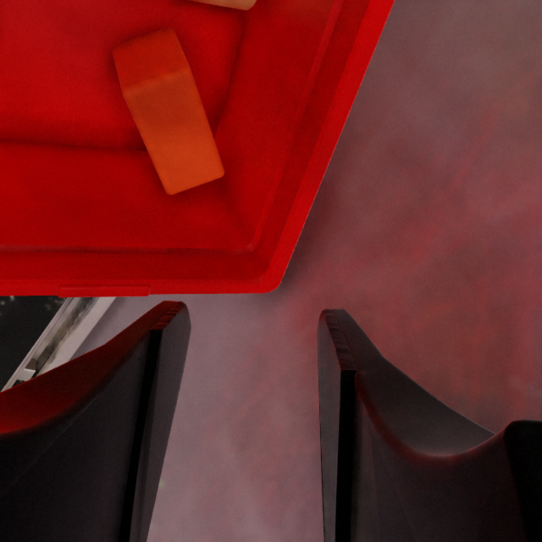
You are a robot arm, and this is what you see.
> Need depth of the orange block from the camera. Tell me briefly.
Its depth is about 19.8 centimeters.
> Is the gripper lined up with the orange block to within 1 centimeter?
no
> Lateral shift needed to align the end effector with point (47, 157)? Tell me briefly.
About 7.9 centimeters to the left.
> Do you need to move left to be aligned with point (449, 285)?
no
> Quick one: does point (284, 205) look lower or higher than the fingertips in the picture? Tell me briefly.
Point (284, 205) is higher in the picture.
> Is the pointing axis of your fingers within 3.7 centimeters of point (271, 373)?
no
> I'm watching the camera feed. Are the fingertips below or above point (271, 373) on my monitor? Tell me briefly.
The fingertips appear above point (271, 373) in the photo.
